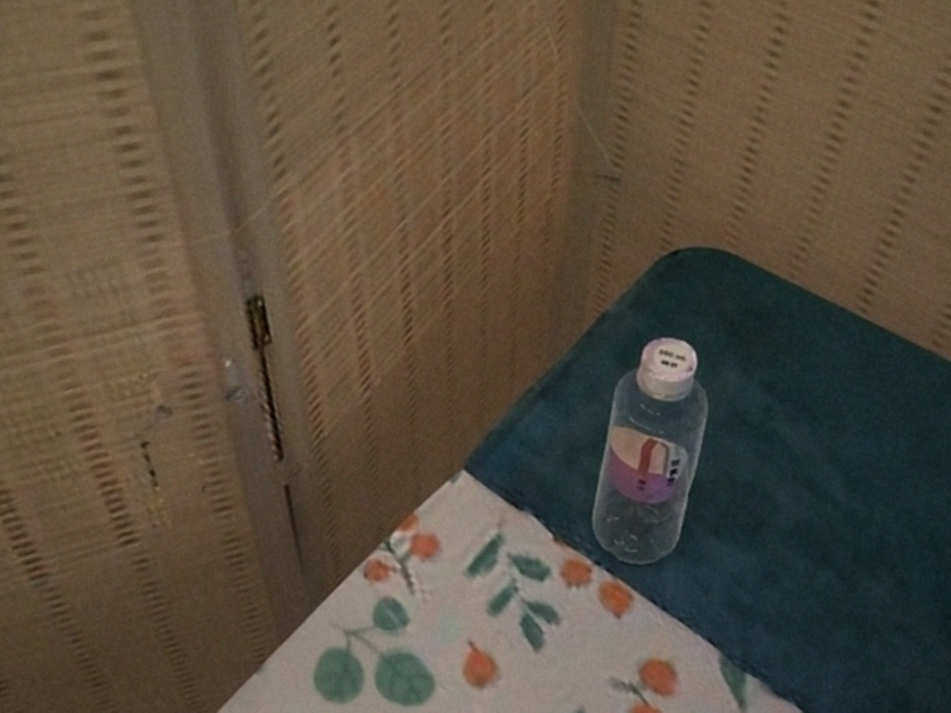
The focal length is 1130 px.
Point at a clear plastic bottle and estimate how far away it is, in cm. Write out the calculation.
Pixel: (643, 532)
Endpoints: (603, 459), (693, 476)
Size in pixels = √((693 − 603)² + (476 − 459)²) = 92 px
True size ≈ 5.4 cm
Depth = focal length × true size ÷ size in pixels = 1130 × 5.4 ÷ 92 = 66.3 cm
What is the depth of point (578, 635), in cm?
69.8
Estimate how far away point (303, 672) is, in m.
0.679
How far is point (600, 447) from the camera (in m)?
0.801
